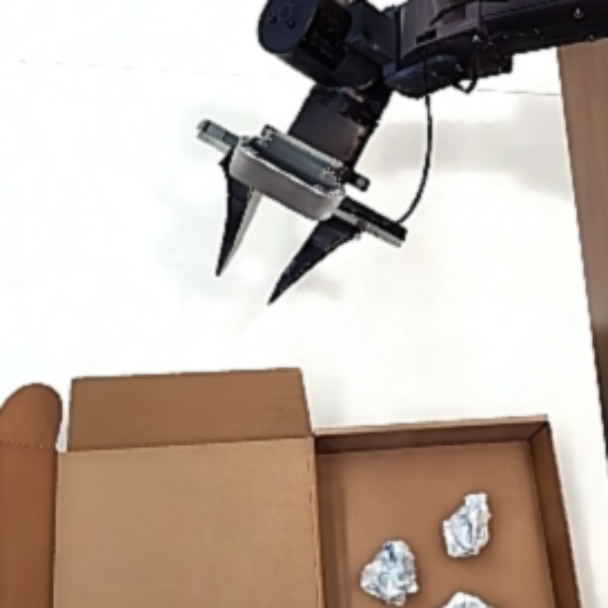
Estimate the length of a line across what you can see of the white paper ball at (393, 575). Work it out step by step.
Physical size ≈ 3.9 cm
Edge pixels: (376, 595), (411, 555)
Size in pixels = √((411 − 376)² + (595 − 555)²) = 53 px
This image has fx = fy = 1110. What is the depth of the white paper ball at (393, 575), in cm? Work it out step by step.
Depth = focal length × physical size ÷ size in pixels = 1110 × 3.9 ÷ 53 = 81.7 cm
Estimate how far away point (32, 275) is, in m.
0.913
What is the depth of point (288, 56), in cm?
76.0
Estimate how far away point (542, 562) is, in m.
0.873
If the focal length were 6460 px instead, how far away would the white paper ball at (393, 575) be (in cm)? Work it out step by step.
Depth = focal length × physical size ÷ size in pixels = 6460 × 3.9 ÷ 53 = 475.4 cm
